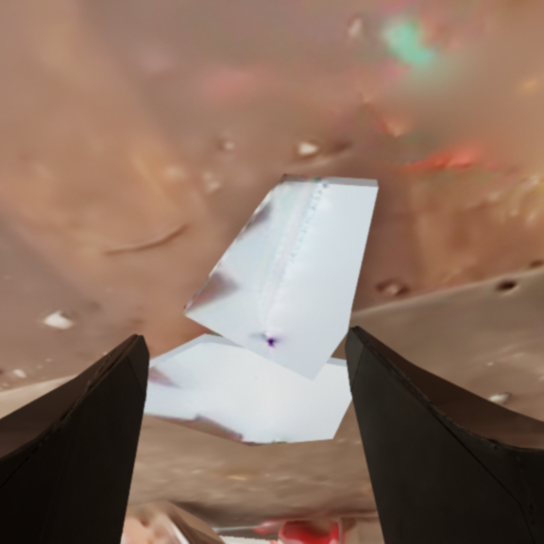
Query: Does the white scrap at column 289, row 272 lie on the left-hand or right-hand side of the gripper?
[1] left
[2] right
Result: [2] right
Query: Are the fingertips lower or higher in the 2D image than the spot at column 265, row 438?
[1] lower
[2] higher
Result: [2] higher
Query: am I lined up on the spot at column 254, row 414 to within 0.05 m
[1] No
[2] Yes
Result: [1] No
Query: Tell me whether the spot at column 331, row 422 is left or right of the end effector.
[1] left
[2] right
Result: [2] right
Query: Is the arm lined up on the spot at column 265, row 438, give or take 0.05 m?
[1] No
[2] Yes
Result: [1] No
